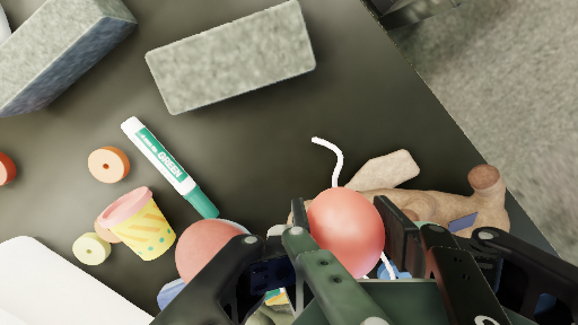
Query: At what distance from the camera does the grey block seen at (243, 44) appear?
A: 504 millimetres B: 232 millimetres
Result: B
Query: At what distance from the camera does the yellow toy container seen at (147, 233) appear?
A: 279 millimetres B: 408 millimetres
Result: A
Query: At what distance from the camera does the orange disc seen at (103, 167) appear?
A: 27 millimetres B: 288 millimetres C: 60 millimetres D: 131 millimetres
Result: B
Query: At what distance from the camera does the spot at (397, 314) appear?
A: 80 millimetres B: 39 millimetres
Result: A
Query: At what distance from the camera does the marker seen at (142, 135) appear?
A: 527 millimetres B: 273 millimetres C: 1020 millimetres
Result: B
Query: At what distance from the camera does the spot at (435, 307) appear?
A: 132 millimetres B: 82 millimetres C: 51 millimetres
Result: B
